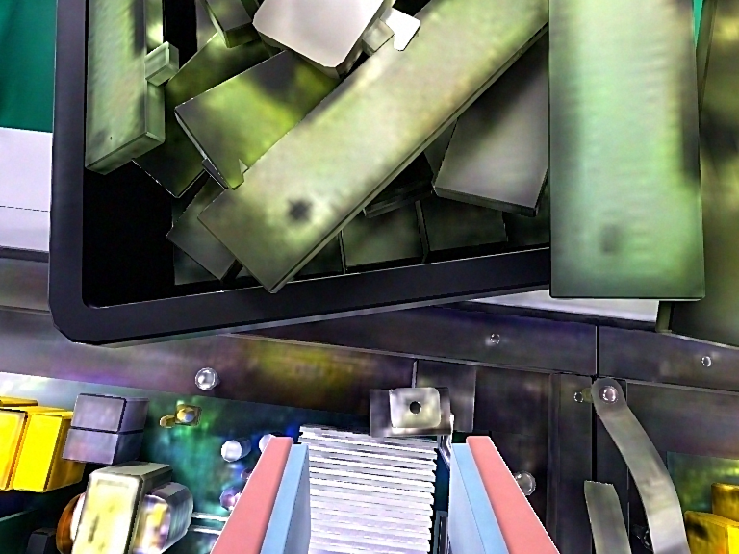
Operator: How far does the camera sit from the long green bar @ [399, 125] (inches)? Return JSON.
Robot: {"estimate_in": 4.1}
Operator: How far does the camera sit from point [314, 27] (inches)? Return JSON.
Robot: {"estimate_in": 4.2}
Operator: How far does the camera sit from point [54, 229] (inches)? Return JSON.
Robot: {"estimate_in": 4.6}
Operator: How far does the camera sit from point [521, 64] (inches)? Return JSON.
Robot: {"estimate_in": 4.6}
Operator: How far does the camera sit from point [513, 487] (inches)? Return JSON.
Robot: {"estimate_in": 2.9}
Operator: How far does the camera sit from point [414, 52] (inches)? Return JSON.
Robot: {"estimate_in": 4.2}
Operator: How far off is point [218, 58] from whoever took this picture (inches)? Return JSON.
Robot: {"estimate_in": 4.8}
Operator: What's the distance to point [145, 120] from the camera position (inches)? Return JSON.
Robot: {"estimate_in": 4.3}
